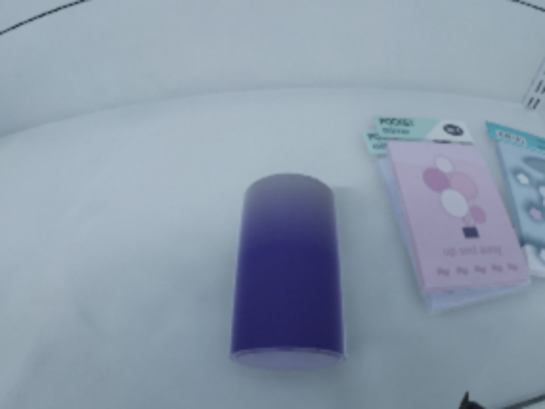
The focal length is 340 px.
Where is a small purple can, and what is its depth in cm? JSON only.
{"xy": [285, 247], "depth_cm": 14.6}
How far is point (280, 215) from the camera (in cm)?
15.4
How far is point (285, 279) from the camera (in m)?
0.14
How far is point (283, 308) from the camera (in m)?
0.13
